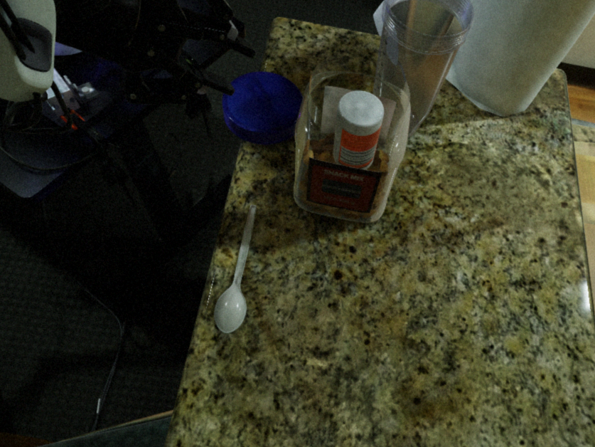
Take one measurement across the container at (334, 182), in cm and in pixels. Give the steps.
Real size ≈ 19.2 cm
Edge pixels: (334, 216), (367, 53)
Apparent size = √((367 - 334)² + (216 - 53)²) = 166 px
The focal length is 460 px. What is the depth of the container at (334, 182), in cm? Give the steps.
Distance = focal length × real size / apparent size = 460 × 19.2 / 166 = 53.2 cm
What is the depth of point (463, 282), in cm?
59.7
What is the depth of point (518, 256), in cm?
62.4
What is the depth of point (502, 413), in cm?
53.5
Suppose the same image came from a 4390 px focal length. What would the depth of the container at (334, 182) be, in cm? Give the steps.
Distance = focal length × real size / apparent size = 4390 × 19.2 / 166 = 507.8 cm
